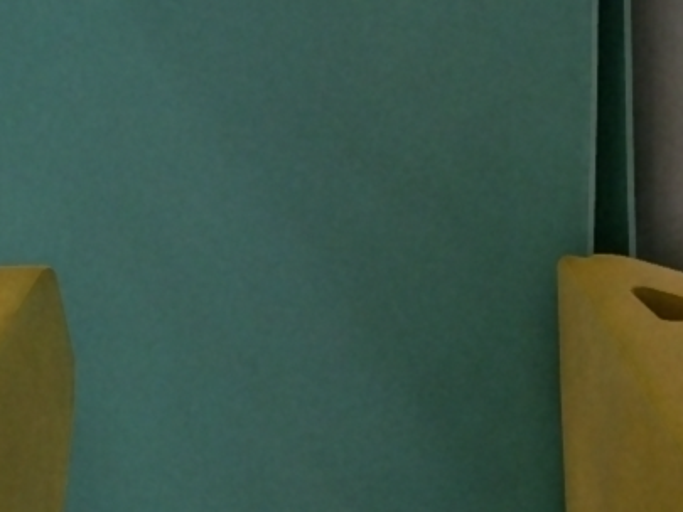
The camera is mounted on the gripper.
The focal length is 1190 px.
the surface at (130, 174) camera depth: 5in
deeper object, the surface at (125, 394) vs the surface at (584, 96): the surface at (125, 394)
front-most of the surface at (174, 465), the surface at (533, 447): the surface at (533, 447)
